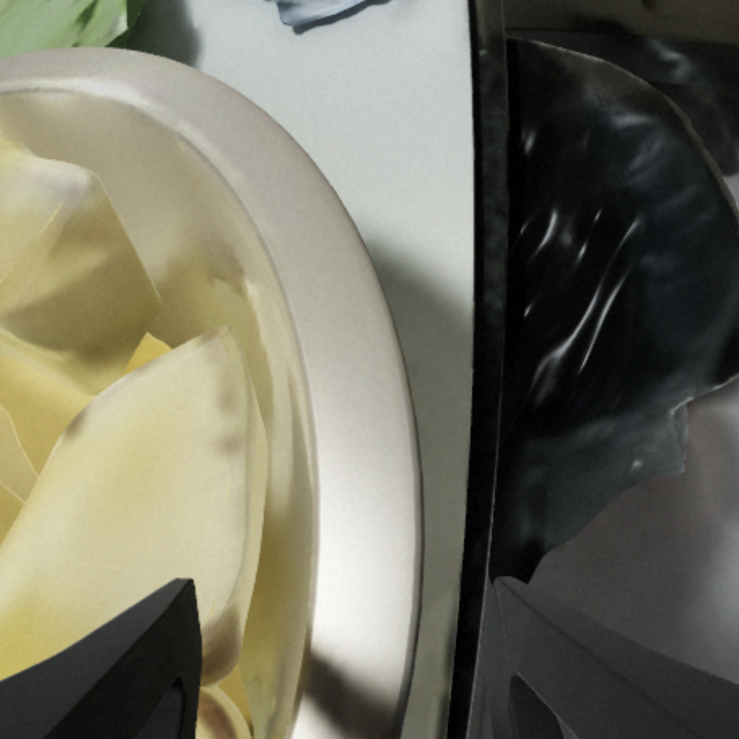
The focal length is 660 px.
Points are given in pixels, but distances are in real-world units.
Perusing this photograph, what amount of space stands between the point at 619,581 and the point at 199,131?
1.11m

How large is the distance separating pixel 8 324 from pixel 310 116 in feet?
0.67

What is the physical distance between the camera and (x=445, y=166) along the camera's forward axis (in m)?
0.26

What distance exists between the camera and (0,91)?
6.27 inches

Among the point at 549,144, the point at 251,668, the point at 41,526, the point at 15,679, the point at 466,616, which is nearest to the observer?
the point at 15,679

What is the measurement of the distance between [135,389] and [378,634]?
63 mm

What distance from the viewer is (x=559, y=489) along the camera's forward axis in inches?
10.91

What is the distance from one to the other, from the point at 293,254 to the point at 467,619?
0.458ft

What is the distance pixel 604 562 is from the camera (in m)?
1.07

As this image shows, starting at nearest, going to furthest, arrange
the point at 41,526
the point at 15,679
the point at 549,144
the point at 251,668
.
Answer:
the point at 15,679, the point at 41,526, the point at 251,668, the point at 549,144

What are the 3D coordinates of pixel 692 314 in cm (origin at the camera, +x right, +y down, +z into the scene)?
(13.8, -2.8, 26.5)

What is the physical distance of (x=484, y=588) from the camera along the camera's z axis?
0.21 meters

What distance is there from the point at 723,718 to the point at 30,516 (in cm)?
11.1

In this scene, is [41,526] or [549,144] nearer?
[41,526]

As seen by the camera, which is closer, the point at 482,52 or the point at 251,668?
the point at 251,668

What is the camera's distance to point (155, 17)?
34.2 cm

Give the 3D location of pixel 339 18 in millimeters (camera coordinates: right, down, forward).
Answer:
(-12, -182, 312)

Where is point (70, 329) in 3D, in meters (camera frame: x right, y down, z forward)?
(-0.059, -0.010, 0.125)

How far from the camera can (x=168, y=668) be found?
0.223 ft

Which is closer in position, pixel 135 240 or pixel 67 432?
pixel 67 432

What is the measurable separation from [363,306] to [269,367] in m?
0.06

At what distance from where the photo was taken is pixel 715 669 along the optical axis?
96.7cm

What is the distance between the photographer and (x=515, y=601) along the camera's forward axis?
7.9 cm
